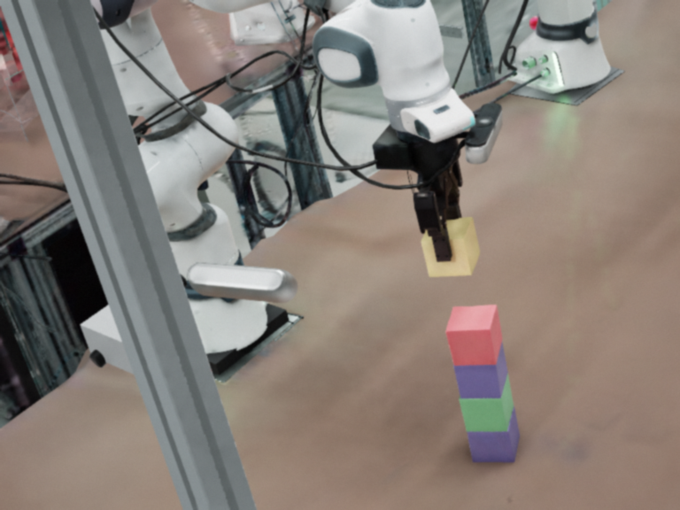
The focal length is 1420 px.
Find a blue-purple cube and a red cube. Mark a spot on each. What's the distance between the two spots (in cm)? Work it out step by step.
Blue-purple cube: at (503, 448), depth: about 199.8 cm
Red cube: at (478, 325), depth: about 190.0 cm
Offset across the image: about 18.4 cm
Depth offset = 199.8 - 190.0 = 9.8 cm
Distance = sqrt(offset across the image^2 + depth offset^2) = sqrt(18.4^2 + 9.8^2) = 20.8 cm
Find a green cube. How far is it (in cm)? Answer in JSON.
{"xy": [487, 421], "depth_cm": 197.7}
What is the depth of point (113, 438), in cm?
226.4
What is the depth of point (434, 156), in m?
1.851
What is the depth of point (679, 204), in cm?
249.0
